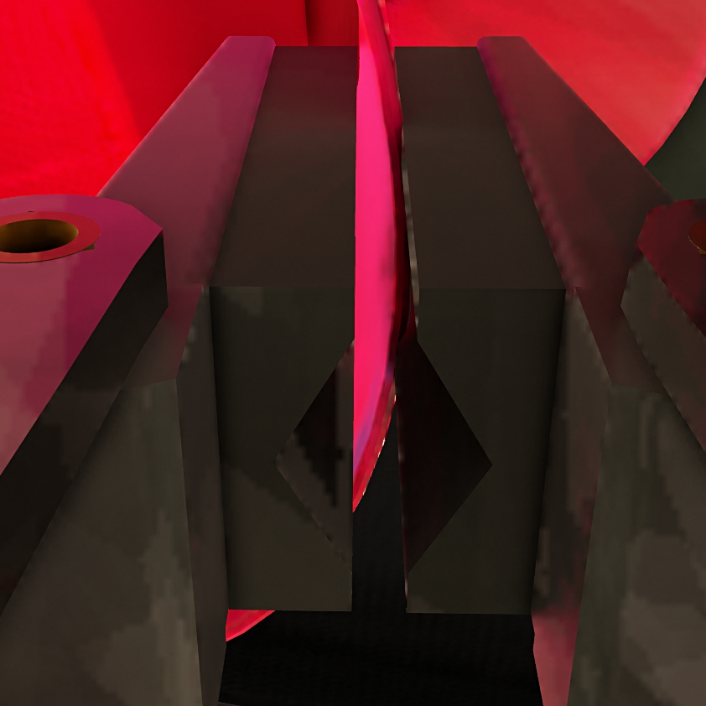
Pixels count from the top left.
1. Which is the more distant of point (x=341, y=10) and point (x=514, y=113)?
point (x=341, y=10)
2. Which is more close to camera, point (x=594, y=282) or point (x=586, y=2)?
point (x=594, y=282)
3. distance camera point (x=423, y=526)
6.9 cm
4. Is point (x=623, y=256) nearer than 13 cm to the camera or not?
yes
